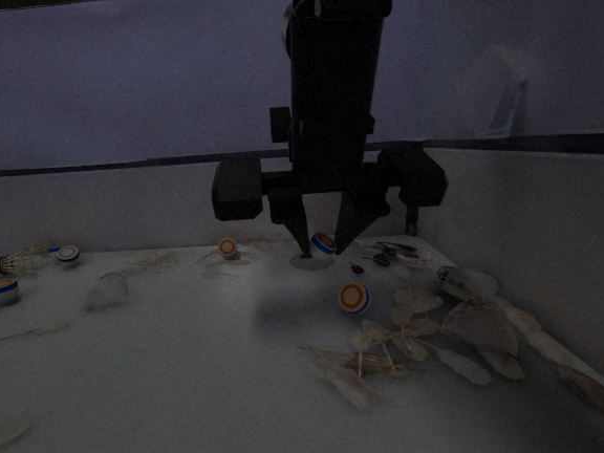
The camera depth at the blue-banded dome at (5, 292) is 306 mm.
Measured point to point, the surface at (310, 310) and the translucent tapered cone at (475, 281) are 147 mm apart.
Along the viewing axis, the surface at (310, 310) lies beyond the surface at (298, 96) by 76 mm.
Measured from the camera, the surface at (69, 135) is 415 mm away.
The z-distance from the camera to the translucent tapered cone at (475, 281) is 273 mm.
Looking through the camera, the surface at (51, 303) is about 310 mm away.
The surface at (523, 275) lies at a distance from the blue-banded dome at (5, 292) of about 507 mm.
